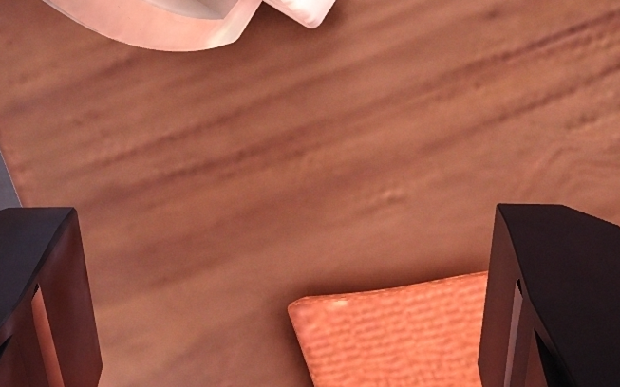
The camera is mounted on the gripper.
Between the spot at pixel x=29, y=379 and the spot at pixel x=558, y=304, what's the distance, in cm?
4.6
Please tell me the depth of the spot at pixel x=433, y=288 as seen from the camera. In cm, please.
18.7
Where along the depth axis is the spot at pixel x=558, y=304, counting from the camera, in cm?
7.2
